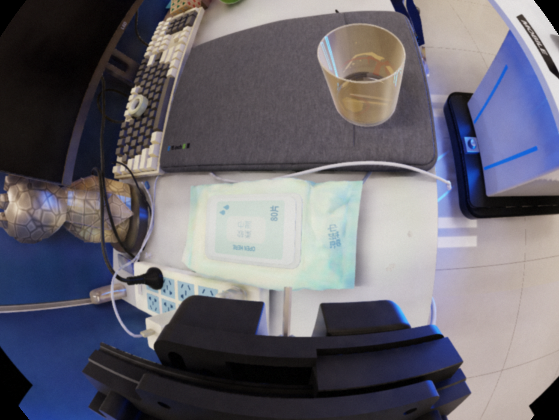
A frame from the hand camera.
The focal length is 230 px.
What is the current distance between the fingertips and the black plug seen at (x=156, y=283)? [millimeters] Don't use digits.
Two hundred forty-seven millimetres.
What is the current distance between the fingertips and the clear cup seen at (x=377, y=67)? [millimeters] Don't use digits.
Two hundred eighty-three millimetres.
